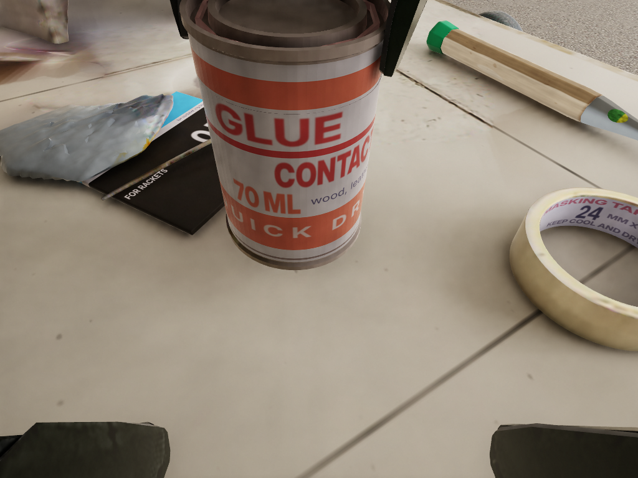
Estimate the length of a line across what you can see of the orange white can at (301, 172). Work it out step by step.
True span ≈ 6.0 cm
Edge pixels: (218, 175), (366, 170)
Apparent span = √((366 − 218)² + (175 − 170)²) = 148 px
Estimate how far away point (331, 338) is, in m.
0.20
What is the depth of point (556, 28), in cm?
132.5
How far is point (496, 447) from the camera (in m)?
0.10
